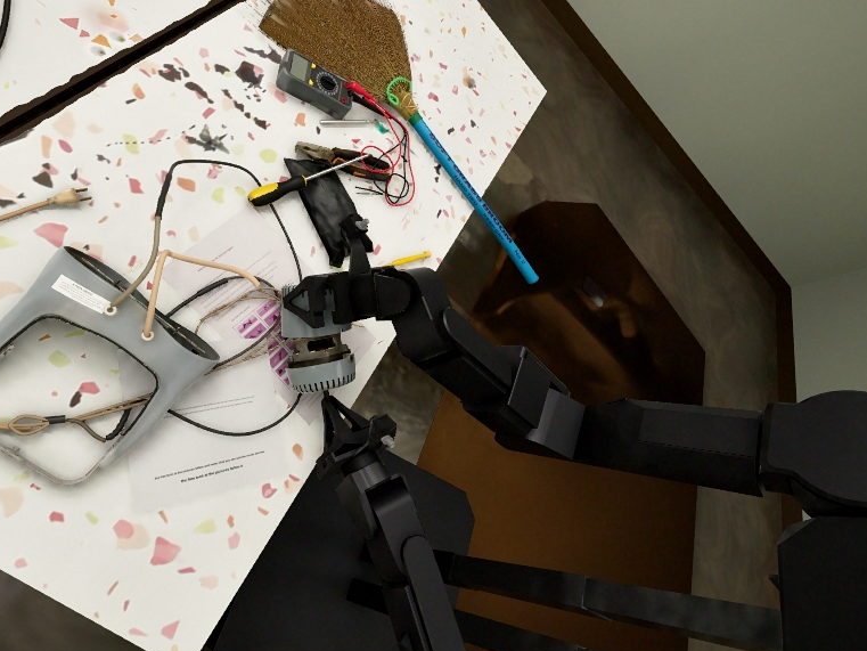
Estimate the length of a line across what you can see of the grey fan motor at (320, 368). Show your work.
True size ~ 9.7 cm
Endpoints: (286, 372), (355, 364)
Size in the image = sqrt((355 - 286)**2 + (372 - 364)**2) = 69 px
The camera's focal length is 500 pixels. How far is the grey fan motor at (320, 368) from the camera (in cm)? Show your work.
Depth = focal length * true size / size in the image = 500 * 9.7 / 69 = 70.3 cm
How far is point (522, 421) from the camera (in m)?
0.686
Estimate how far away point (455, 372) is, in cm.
63.3
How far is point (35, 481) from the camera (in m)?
0.554
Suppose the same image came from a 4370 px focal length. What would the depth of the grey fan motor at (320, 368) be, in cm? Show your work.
Depth = focal length * true size / size in the image = 4370 * 9.7 / 69 = 614.3 cm
